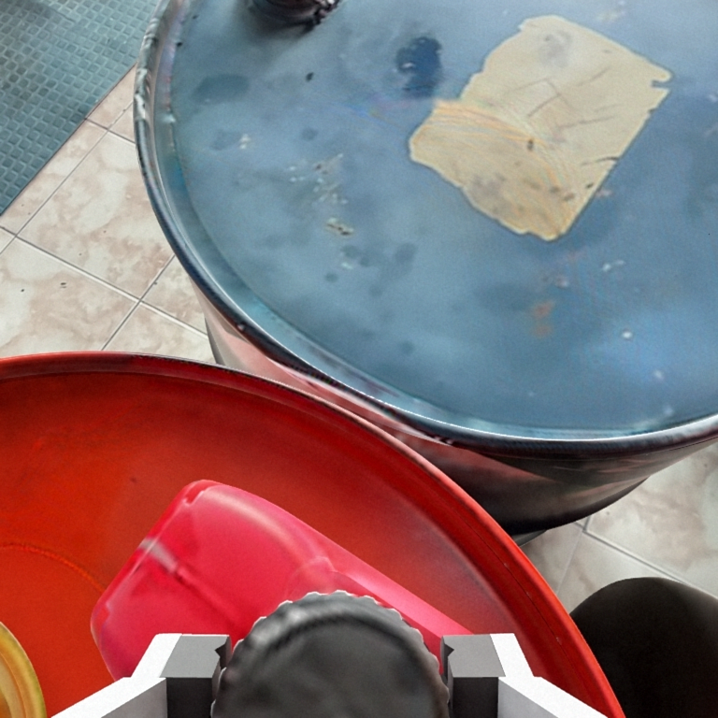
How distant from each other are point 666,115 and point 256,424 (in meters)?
0.390

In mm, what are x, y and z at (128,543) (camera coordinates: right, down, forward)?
(-122, 98, 346)

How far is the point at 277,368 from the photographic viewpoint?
1.379 ft

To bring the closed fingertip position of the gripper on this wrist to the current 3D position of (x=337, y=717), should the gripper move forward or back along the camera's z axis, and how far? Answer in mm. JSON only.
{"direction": "back", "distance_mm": 25}

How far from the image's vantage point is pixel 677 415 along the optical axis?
40.3cm

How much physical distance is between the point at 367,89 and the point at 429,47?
0.067 m

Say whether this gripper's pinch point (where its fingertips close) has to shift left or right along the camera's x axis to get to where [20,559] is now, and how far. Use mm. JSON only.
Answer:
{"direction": "left", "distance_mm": 173}

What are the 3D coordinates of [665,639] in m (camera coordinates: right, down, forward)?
(0.289, 0.264, 0.614)

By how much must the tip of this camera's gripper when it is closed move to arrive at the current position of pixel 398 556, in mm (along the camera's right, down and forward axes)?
(26, 42, 212)

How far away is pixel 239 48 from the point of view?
512mm

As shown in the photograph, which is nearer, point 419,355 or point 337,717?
point 337,717

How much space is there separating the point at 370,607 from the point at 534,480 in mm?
334

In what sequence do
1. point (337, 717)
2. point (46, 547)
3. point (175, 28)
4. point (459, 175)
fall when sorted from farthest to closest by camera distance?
point (175, 28), point (459, 175), point (46, 547), point (337, 717)

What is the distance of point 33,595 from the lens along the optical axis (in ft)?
1.097

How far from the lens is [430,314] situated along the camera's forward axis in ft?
1.395

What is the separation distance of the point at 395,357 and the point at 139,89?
0.874 ft

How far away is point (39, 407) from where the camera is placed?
0.374 m

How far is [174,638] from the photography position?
129 mm

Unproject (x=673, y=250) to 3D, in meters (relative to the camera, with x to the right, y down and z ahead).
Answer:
(0.218, -0.075, 0.451)

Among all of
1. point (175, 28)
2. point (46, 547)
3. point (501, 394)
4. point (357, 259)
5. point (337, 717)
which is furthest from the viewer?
point (175, 28)

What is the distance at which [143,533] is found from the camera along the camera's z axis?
1.142ft

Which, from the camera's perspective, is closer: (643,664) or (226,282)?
(226,282)

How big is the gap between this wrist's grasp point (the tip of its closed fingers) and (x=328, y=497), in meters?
0.223

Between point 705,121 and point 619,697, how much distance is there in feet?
1.741

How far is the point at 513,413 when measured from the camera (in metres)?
0.400

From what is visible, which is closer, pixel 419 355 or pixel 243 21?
pixel 419 355

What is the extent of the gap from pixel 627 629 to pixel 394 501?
0.476 m
